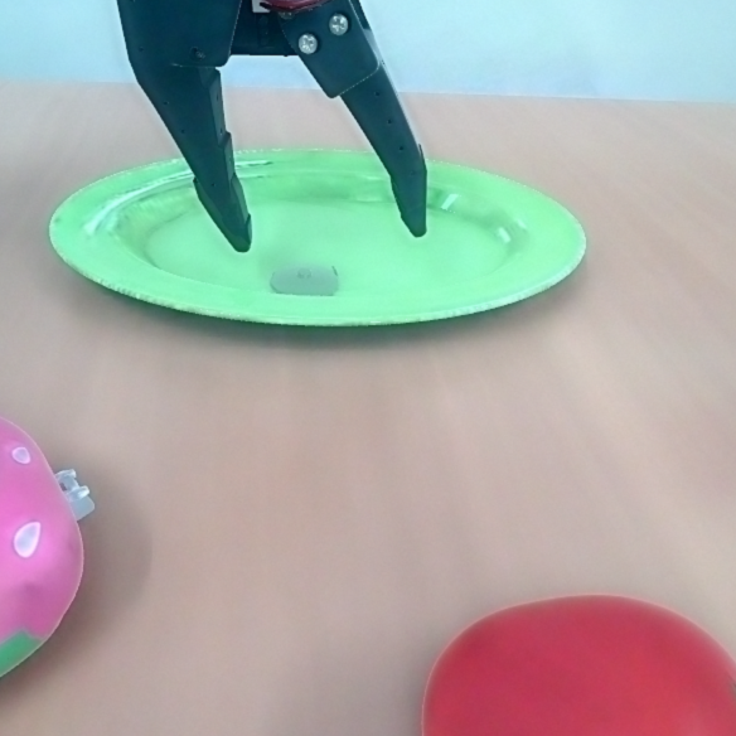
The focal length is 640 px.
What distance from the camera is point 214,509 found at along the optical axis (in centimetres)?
17.0

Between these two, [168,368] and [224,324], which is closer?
[168,368]

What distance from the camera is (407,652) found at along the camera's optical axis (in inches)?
5.62

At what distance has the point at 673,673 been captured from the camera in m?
0.088

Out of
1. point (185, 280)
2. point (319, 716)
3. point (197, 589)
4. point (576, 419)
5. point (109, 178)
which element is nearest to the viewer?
point (319, 716)

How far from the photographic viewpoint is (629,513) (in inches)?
6.99

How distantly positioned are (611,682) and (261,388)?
0.144 metres

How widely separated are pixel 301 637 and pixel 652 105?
0.525 m

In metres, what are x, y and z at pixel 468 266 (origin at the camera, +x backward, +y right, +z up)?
(-0.274, 0.043, 0.044)

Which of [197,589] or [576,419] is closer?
[197,589]

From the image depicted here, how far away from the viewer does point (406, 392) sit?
21.2 centimetres

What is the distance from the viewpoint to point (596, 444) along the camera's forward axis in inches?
7.82

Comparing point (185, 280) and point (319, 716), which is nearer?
point (319, 716)

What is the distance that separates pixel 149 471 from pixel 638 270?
0.227m

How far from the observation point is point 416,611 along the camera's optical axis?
15.1 cm

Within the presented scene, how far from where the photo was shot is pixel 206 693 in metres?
0.133

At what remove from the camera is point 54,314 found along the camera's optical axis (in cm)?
23.4

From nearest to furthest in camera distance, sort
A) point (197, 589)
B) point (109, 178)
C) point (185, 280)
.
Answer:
point (197, 589), point (185, 280), point (109, 178)

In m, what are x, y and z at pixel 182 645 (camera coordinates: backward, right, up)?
(-0.141, -0.040, -0.060)

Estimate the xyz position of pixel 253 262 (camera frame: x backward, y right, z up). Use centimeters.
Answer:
(-26.5, -4.7, 4.4)

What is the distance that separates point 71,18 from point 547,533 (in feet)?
1.582

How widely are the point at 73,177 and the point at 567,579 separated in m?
0.302

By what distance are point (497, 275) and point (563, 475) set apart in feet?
0.310
